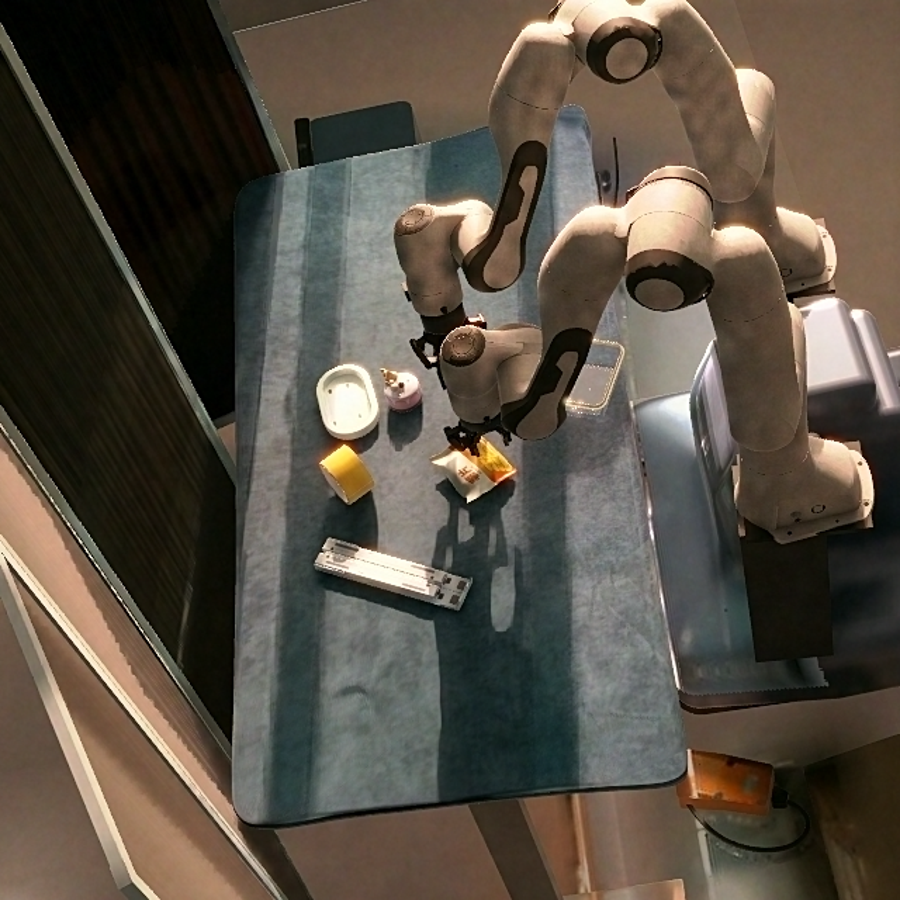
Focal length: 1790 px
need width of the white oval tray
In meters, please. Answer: 0.10 m
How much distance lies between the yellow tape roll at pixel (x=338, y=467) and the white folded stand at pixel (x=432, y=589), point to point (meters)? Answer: 0.28 m
